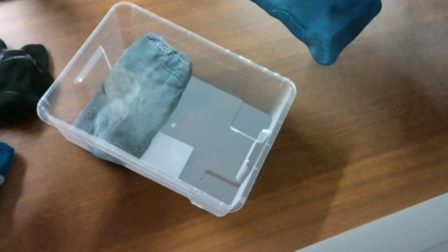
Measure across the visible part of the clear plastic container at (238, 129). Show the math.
Real size ≈ 38.9 cm
Edge pixels: (73, 57), (266, 154)
Apparent size = sqrt((266 - 73)^2 + (154 - 57)^2) = 216 px
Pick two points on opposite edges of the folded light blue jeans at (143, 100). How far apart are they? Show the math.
Real size ≈ 14.6 cm
Edge pixels: (107, 76), (169, 117)
Apparent size = sqrt((169 - 107)^2 + (117 - 76)^2) = 74 px
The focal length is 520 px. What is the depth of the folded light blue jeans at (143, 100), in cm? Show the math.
Distance = focal length * real size / apparent size = 520 * 14.6 / 74 = 102.6 cm
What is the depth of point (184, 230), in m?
0.949
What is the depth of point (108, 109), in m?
0.957
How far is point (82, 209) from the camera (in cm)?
93.7
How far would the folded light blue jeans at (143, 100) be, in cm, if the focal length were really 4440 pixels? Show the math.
Distance = focal length * real size / apparent size = 4440 * 14.6 / 74 = 876.0 cm
